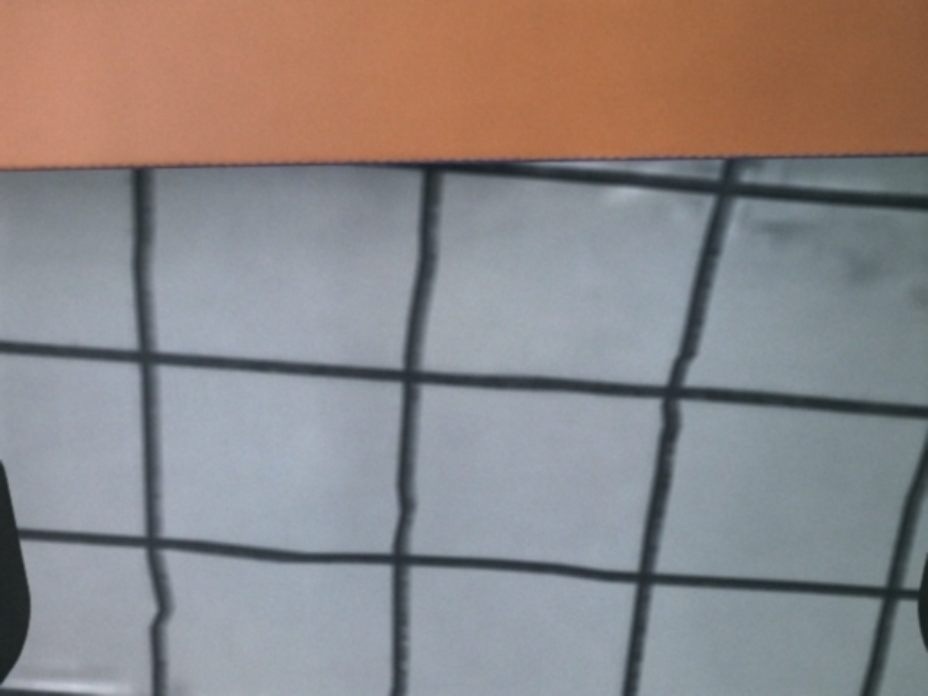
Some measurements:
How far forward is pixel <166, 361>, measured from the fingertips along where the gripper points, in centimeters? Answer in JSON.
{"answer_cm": 7.0}
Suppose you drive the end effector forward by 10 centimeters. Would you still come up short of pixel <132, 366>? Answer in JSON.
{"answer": false}
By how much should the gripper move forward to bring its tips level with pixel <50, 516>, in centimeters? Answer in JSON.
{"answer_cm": 6.9}
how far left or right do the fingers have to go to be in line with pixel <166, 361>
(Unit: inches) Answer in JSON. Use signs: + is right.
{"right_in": -2.1}
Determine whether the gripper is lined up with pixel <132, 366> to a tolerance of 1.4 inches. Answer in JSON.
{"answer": false}
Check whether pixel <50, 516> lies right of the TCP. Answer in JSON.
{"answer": false}
